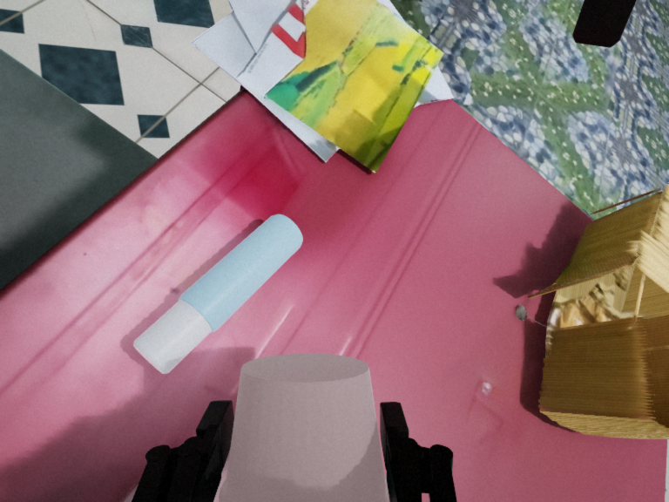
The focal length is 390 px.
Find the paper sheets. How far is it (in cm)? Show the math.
Position in the image: (341, 80)
Edges: (305, 45), (413, 108)
Apparent span = √((413 − 305)² + (108 − 45)²) = 125 px
Physical span ≈ 10.4 cm
Distance = focal length × physical span / apparent span = 390 × 10.4 / 125 = 32.4 cm
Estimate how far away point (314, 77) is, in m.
0.308
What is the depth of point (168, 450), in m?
0.134
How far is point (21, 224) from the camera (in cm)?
44.6
